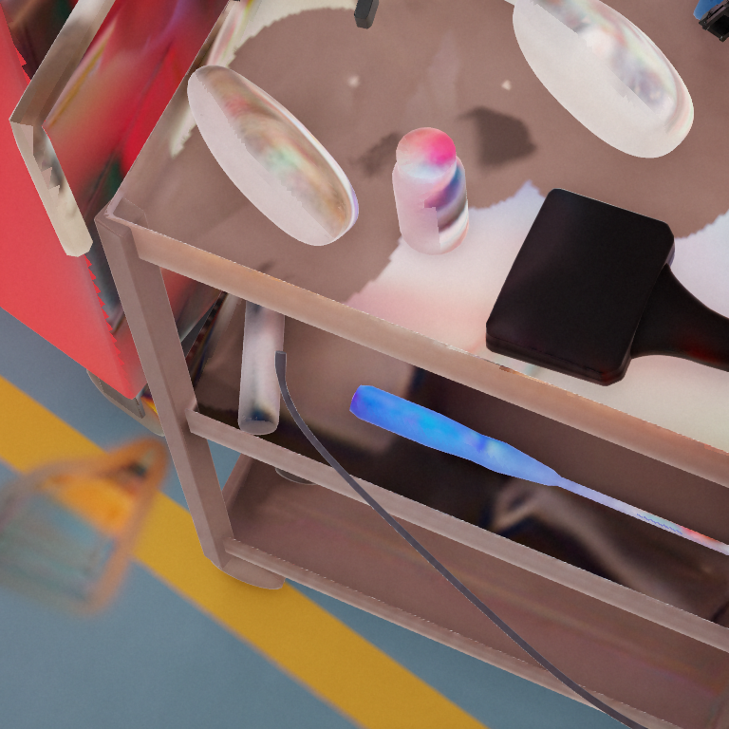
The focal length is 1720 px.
What's the distance from my viewpoint to the blue screwdriver @ column 397, row 418? Tell me briefly.
The camera is 1.46 m from the blue screwdriver @ column 397, row 418.

If you measured straight from the thin dark cable @ column 281, row 360 to the blue screwdriver @ column 397, row 418 with a ruler, what would you get? Tell me briefly.
roughly 0.42 m

Please report the distance between the lens and the thin dark cable @ column 281, row 360. Tell me briefly.
1.05 m from the camera.

Pick the farther one: the spot at column 626, row 692 or the spot at column 695, row 94. Tell me briefly.
The spot at column 626, row 692 is farther.

